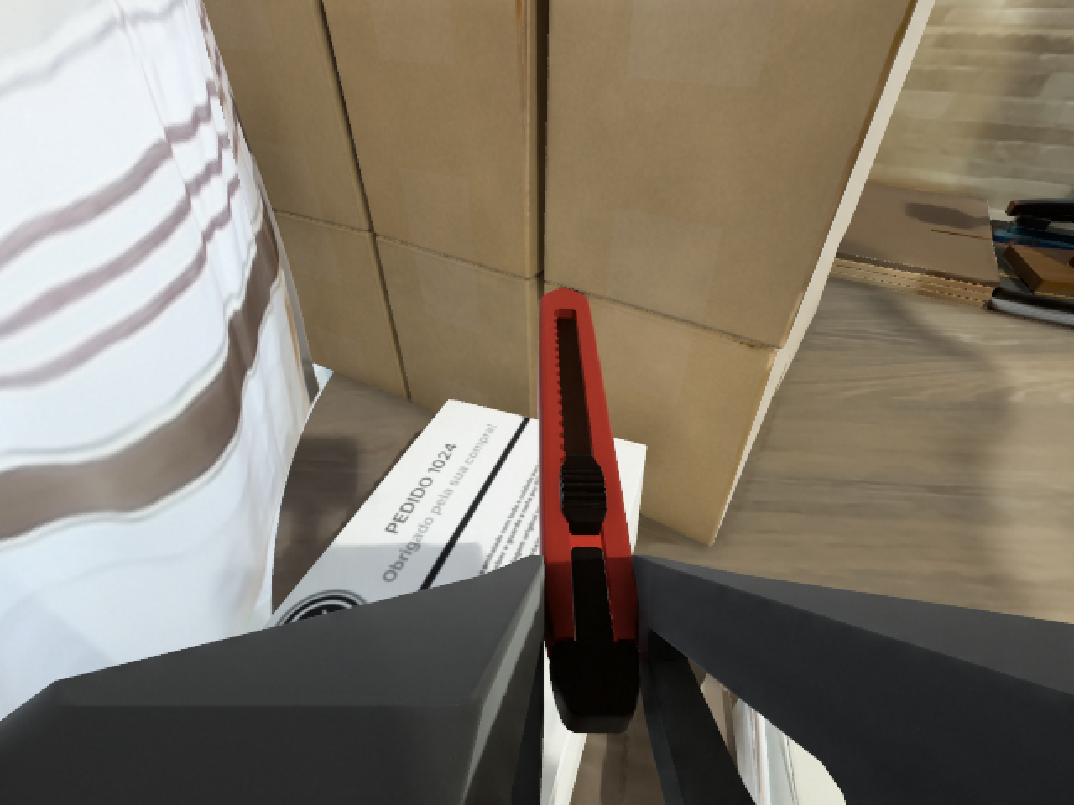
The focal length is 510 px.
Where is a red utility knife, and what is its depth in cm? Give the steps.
Position in the image: (599, 562)
Endpoints: (538, 514), (623, 509)
Span in pixels = √((623 - 538)² + (514 - 509)²) = 85 px
Actual span ≈ 1.6 cm
Depth = focal length · actual span / span in pixels = 510 · 1.6 / 85 = 9.6 cm
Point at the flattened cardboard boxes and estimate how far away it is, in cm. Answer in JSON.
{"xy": [920, 235], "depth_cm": 53.4}
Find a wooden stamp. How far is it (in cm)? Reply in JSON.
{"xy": [1044, 272], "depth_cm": 45.0}
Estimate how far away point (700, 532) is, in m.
0.28
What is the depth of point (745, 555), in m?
0.28
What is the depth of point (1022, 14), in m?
0.53
